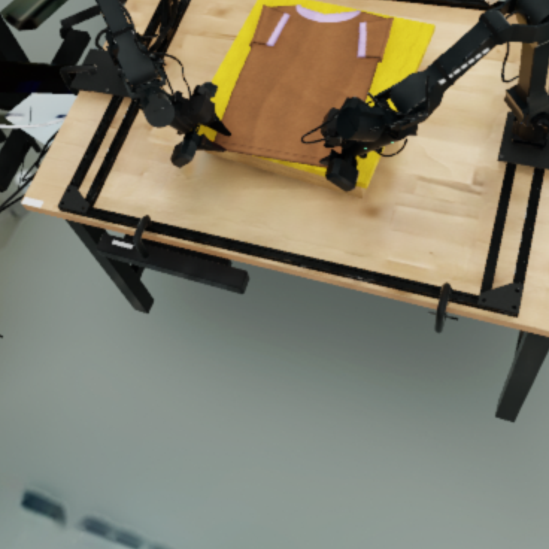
Tell me if the board at (226, 69) is farther away than pixel (123, 72). Return JSON.
Answer: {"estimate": true}
What's the depth to pixel (320, 120)? I need it in m. Return JSON.
Answer: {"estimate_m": 1.61}
What depth does the camera see pixel (148, 151) at? I need it in m. Return JSON.
Answer: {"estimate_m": 1.77}
Is pixel (224, 30) in front of pixel (208, 126), as seen from the camera? Return JSON.
Answer: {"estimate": false}
Does pixel (182, 266) fall at a range of less than 0.8 meters from the camera? Return JSON.
Answer: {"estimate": false}
How far away from the viewer does pixel (442, 106) sit? I need it in m. Return JSON.
Answer: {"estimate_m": 1.71}
Estimate, in the real 3D scene, the distance from the board at (226, 69) to pixel (123, 72). I need it in m. Return JSON.
Answer: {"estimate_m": 0.33}
